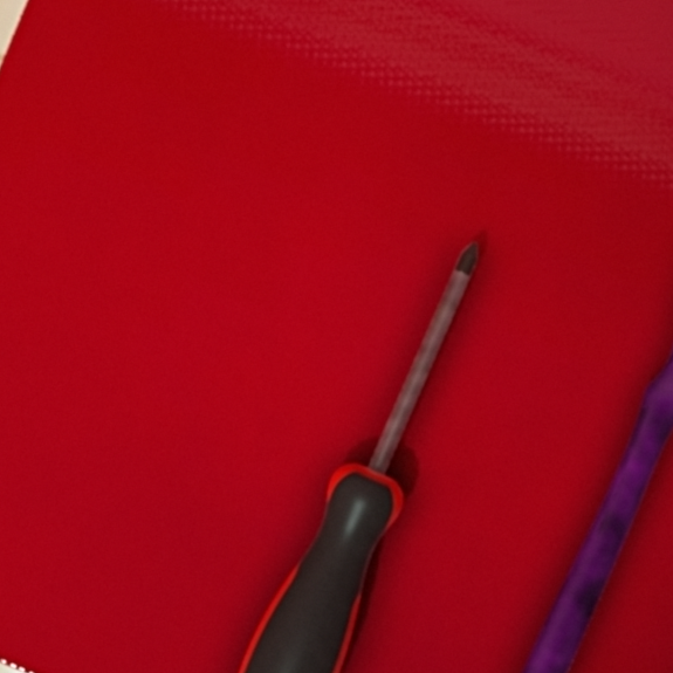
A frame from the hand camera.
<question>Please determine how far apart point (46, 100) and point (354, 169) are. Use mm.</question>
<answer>Measured in 3D, the distance from point (46, 100) to point (354, 169) is 90 millimetres.</answer>
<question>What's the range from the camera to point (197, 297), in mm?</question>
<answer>The camera depth at point (197, 297) is 399 millimetres.</answer>
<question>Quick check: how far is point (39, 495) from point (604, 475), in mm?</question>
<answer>The distance separating point (39, 495) and point (604, 475) is roughly 158 millimetres.</answer>
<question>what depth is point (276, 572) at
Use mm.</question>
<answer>The camera depth at point (276, 572) is 400 millimetres.</answer>
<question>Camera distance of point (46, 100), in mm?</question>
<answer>As far as I can tell, point (46, 100) is 398 millimetres from the camera.</answer>
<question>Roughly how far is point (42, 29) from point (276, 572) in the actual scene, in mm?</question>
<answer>Point (42, 29) and point (276, 572) sit about 167 millimetres from each other.</answer>
